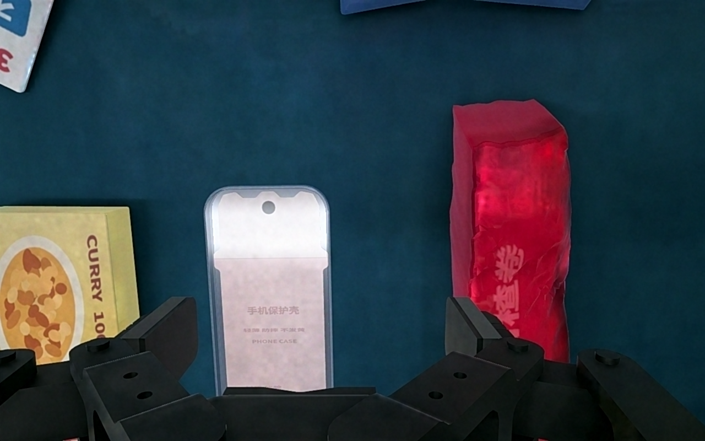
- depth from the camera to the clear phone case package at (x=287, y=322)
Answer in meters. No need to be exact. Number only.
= 0.25
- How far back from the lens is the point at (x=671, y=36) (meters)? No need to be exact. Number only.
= 0.23
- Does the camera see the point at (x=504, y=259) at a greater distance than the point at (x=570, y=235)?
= No.
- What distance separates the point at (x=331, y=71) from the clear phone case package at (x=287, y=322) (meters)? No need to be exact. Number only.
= 0.14
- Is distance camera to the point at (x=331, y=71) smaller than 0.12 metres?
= No.
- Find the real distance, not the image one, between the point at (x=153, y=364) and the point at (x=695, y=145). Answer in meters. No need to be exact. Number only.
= 0.28
